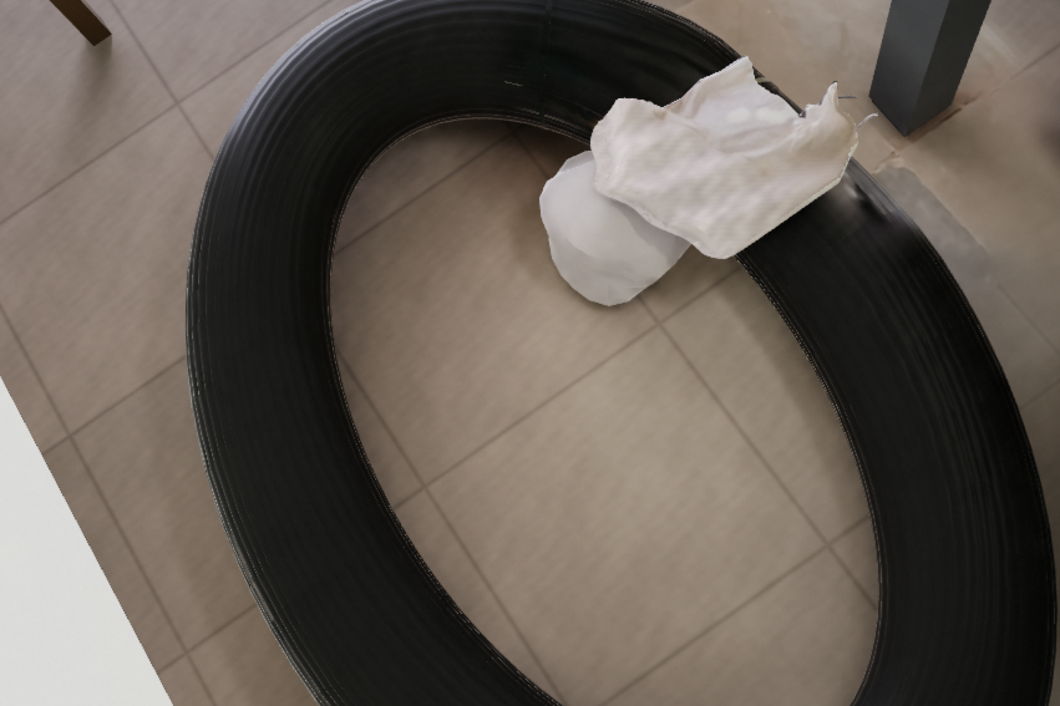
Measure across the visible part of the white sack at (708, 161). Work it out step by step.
True size ~ 57.7 cm
Edge pixels: (548, 232), (839, 105)
Size in pixels = sqrt((839 - 548)**2 + (232 - 105)**2) = 318 px
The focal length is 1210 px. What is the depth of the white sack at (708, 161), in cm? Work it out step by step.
Depth = focal length * true size / size in pixels = 1210 * 57.7 / 318 = 219.6 cm
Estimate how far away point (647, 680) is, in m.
2.200
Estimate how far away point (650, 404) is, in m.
2.344
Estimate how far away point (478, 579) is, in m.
2.299
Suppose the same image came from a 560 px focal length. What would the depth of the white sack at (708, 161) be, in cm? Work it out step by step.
Depth = focal length * true size / size in pixels = 560 * 57.7 / 318 = 101.6 cm
